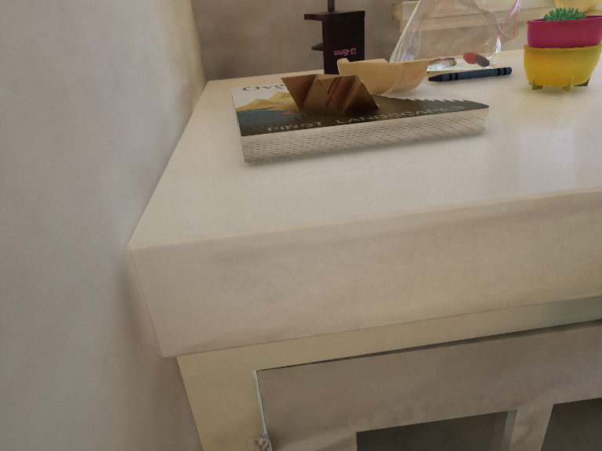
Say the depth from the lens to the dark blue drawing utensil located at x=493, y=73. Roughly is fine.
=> 17 in
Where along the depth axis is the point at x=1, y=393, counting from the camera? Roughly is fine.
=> 4 in
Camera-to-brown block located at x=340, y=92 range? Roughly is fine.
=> 11 in
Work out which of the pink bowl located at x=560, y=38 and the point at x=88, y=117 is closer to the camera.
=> the point at x=88, y=117
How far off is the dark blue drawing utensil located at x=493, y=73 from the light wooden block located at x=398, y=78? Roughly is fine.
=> 7 in
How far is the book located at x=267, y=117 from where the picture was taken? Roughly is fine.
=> 11 in
